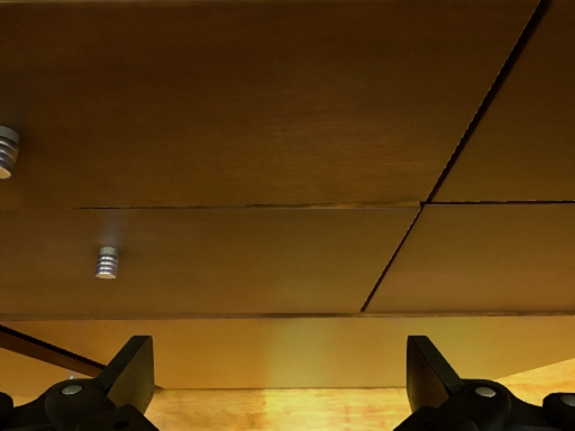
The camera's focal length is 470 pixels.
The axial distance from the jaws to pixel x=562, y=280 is 17.9 cm.
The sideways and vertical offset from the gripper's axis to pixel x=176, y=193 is 4.9 cm left and 5.3 cm up.
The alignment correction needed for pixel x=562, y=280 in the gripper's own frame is 20.7 cm right and 2.1 cm down.
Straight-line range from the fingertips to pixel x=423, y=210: 11.3 cm.
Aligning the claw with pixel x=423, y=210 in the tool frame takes 7.3 cm right and 4.2 cm up.
